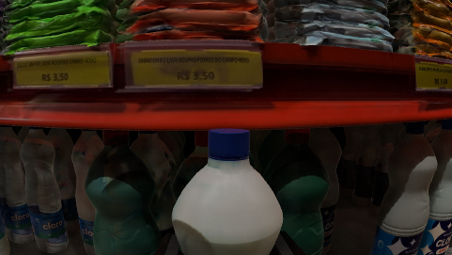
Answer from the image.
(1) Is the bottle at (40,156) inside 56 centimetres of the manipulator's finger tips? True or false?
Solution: True.
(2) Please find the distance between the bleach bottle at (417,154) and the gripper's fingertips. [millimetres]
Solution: ~251 millimetres.
